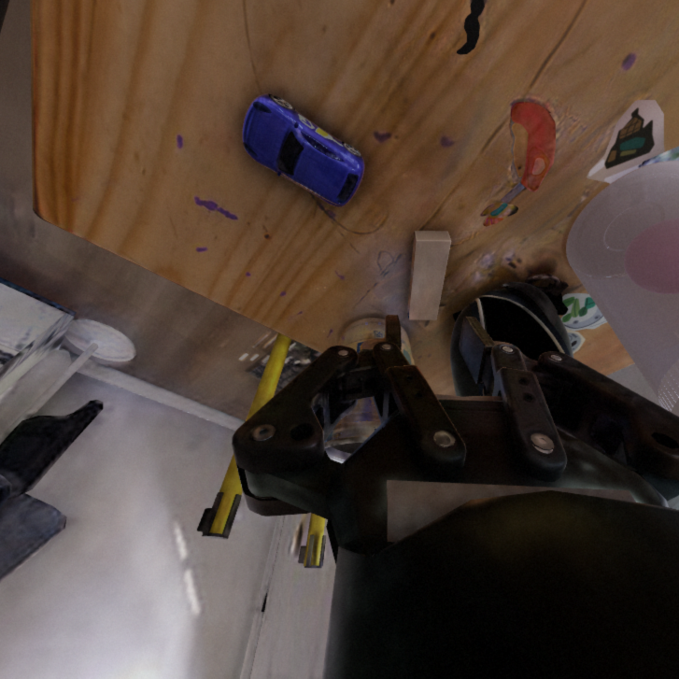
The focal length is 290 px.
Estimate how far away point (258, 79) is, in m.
0.152
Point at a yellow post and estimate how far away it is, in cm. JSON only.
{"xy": [307, 556], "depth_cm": 109.9}
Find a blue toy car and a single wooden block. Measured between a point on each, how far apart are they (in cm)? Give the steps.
Blue toy car: at (265, 134), depth ≈ 15.4 cm
Single wooden block: at (434, 243), depth ≈ 20.0 cm
Offset in the image plane ≈ 10.8 cm
Depth offset = 20.0 − 15.4 = 4.6 cm
Straight-line distance = √(offset in the image plane² + depth offset²) = √(10.8² + 4.6²) = 11.7 cm
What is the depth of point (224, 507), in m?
0.801
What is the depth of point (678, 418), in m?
0.089
